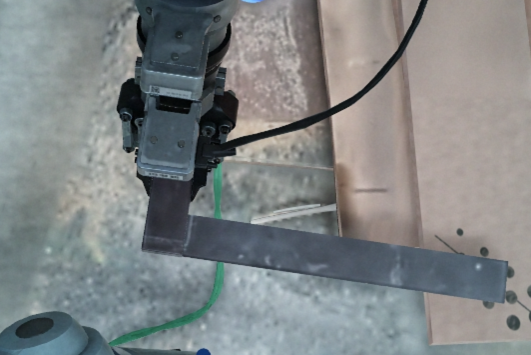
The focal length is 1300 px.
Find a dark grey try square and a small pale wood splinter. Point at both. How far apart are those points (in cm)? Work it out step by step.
Dark grey try square: pixel (167, 232), depth ~ 108.3 cm
Small pale wood splinter: pixel (264, 220), depth ~ 124.7 cm
Difference across the image ~ 8.4 cm
Depth difference = 124.7 - 108.3 = 16.4 cm
Straight-line distance = sqrt(difference across the image**2 + depth difference**2) = sqrt(8.4**2 + 16.4**2) = 18.4 cm
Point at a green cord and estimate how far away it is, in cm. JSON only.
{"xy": [181, 322], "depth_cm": 121.9}
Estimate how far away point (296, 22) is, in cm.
126.4
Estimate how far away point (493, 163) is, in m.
1.176
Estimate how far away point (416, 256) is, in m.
1.090
